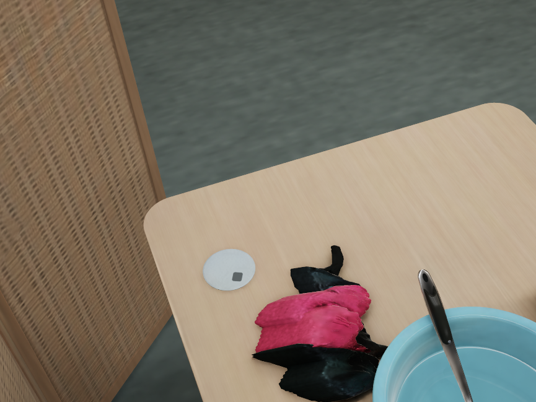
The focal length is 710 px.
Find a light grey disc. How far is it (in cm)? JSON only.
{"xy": [233, 274], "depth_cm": 104.3}
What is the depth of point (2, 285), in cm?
124.8
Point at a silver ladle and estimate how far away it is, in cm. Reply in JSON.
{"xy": [453, 360], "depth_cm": 85.3}
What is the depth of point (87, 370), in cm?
155.1
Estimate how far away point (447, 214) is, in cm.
111.2
